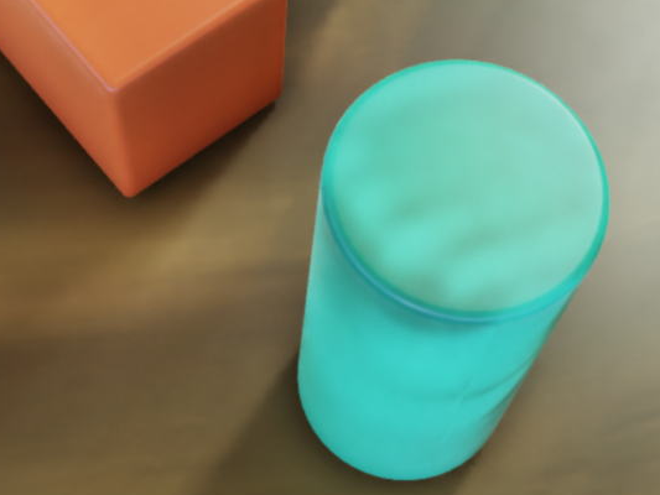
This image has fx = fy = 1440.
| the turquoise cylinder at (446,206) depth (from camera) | 139mm. |
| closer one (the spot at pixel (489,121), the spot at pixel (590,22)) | The spot at pixel (489,121). |
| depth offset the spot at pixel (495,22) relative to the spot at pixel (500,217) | 82mm. |
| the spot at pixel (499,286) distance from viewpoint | 136mm. |
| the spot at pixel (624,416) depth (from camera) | 197mm. |
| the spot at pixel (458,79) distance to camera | 144mm. |
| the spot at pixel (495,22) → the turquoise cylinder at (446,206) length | 88mm. |
